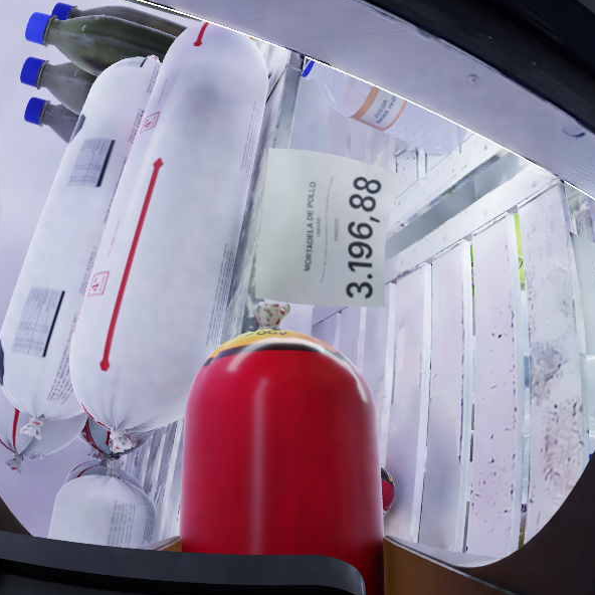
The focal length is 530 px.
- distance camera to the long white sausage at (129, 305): 9 inches
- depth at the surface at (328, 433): 5 inches
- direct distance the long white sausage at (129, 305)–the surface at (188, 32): 8 inches
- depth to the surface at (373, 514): 5 inches
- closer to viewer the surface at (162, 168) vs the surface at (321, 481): The surface at (321, 481)
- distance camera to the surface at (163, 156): 11 inches
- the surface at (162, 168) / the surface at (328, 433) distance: 7 inches
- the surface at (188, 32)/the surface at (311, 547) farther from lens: The surface at (188, 32)
